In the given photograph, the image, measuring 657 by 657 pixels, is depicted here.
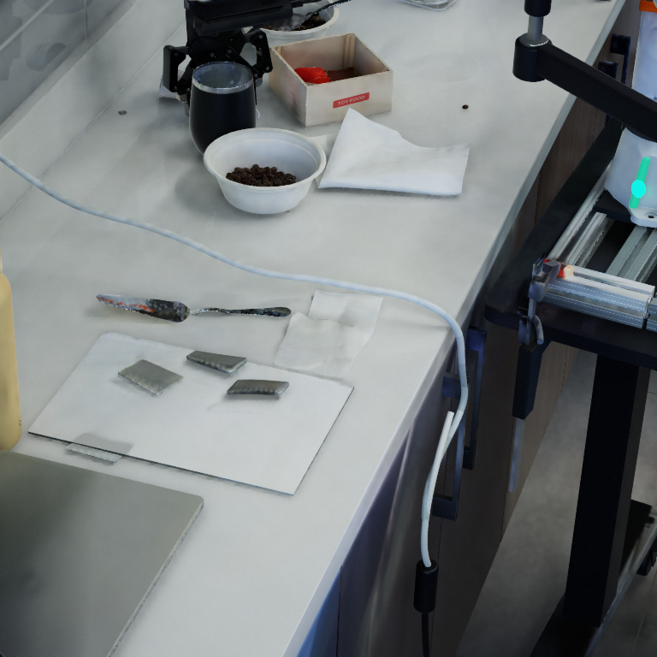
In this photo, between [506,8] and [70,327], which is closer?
[70,327]

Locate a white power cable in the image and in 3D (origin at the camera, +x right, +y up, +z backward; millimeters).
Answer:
[334,283], at (7, 52, -2250)

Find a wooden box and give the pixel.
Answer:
(378, 88)

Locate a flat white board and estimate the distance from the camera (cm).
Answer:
(112, 417), 210.7 cm

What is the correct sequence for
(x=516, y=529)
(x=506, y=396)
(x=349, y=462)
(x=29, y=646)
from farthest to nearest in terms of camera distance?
(x=516, y=529) > (x=506, y=396) > (x=349, y=462) > (x=29, y=646)

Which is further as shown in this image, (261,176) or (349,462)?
(261,176)

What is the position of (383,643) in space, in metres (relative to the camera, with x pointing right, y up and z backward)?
(0.066, -0.379, -2.346)

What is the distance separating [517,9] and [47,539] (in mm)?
1388

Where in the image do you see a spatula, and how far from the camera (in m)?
(147, 306), 2.275 m

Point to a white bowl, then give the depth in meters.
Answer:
(299, 152), 2.523 meters

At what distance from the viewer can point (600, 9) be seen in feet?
9.814

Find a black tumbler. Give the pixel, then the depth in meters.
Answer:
(221, 89), 2.500 meters

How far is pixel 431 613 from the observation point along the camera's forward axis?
2.630 metres

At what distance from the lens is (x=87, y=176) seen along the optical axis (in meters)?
2.532

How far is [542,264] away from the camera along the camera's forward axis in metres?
2.322

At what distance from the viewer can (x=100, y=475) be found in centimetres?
200.5

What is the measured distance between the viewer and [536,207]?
9.060ft

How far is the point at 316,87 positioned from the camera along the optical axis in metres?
2.625

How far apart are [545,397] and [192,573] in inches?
56.90

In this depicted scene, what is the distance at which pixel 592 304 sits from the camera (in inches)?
93.37

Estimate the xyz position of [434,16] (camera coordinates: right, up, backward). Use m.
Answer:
(0.160, 0.472, -2.953)

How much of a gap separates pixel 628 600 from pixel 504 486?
1.055 ft

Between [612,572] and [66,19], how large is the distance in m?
1.145
